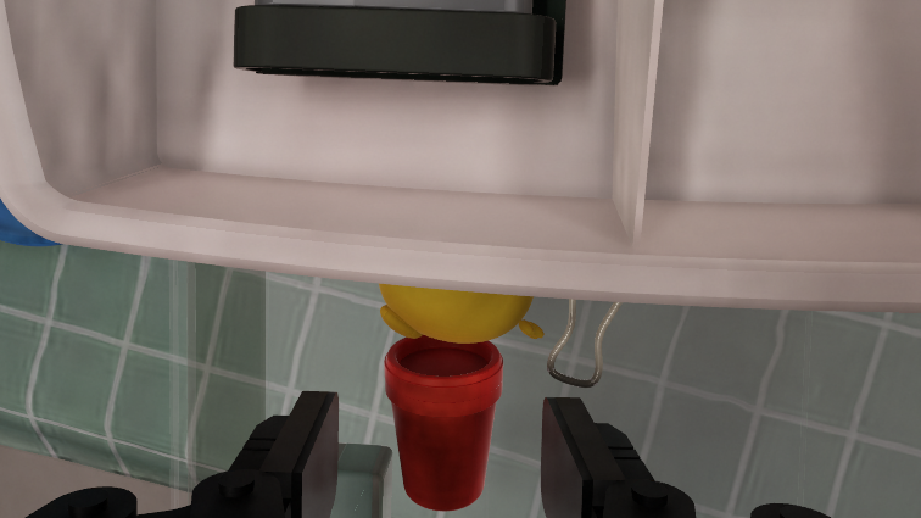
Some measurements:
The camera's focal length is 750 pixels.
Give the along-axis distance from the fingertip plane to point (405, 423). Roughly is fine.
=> 2 cm
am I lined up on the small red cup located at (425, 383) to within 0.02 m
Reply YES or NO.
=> YES
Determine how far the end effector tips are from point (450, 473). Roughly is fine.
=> 2 cm
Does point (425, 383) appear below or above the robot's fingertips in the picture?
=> above
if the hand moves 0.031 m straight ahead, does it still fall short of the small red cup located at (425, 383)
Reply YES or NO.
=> NO
